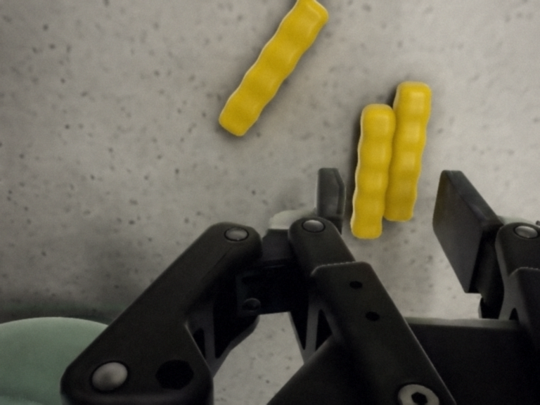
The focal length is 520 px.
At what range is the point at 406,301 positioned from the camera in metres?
0.23

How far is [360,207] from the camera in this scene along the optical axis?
197 millimetres

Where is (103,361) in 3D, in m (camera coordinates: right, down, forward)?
(-0.027, 0.026, 0.084)

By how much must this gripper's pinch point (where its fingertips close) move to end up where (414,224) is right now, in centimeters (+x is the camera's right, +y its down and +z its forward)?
(2.1, 1.3, 4.1)

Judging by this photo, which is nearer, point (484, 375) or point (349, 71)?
point (484, 375)

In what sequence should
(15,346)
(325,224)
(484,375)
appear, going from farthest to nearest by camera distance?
(15,346) → (325,224) → (484,375)

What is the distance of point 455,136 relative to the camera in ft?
0.64

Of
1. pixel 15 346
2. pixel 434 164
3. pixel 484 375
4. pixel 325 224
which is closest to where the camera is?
pixel 484 375

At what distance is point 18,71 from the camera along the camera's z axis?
0.621ft

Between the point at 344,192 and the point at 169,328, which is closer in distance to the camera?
the point at 169,328

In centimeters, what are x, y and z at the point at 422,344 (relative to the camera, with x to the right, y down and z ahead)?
(2.7, 2.5, 9.3)

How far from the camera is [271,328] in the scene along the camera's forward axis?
24.2cm

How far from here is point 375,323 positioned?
0.289 ft

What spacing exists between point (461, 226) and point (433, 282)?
0.09 metres

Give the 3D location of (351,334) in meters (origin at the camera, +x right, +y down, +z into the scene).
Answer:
(0.014, 0.022, 0.086)

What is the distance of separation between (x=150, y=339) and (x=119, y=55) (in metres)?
0.13

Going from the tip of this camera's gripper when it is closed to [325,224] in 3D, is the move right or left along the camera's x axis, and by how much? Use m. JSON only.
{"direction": "left", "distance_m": 0.024}

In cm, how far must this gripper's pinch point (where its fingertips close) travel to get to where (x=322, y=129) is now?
3.8

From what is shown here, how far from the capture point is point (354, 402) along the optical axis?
0.266ft

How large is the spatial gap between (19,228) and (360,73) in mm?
156

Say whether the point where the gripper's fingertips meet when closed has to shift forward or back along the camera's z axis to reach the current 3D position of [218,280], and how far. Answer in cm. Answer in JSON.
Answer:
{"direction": "back", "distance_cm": 6.5}

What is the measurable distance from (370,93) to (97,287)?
5.79 inches

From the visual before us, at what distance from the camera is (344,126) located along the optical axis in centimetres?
19.4

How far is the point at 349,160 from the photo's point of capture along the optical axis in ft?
0.66

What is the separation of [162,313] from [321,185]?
0.07 meters

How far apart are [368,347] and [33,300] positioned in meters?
0.20
